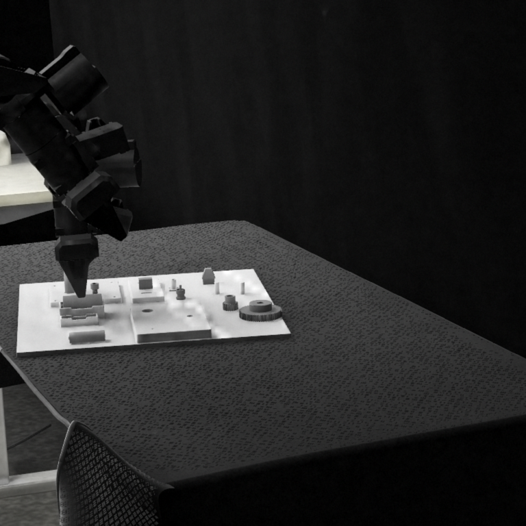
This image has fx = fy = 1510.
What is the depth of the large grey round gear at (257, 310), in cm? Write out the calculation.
Real size ≈ 6.3 cm
Edges: (239, 310), (282, 310)
Size in the image = 282 - 239 = 43 px
Distance = focal length × real size / size in the image = 1510 × 6.3 / 43 = 221.2 cm
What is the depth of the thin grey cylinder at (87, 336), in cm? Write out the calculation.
Real size ≈ 5.2 cm
Edges: (68, 338), (105, 335)
Size in the image = √((105 - 68)² + (338 - 335)²) = 37 px
Distance = focal length × real size / size in the image = 1510 × 5.2 / 37 = 212.2 cm
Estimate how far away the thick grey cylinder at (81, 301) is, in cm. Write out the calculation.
Real size ≈ 5.7 cm
Edges: (63, 302), (101, 300)
Size in the image = √((101 - 63)² + (302 - 300)²) = 38 px
Distance = focal length × real size / size in the image = 1510 × 5.7 / 38 = 226.5 cm
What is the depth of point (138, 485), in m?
1.616
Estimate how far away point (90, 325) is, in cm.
219.6
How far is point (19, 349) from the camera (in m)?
2.094
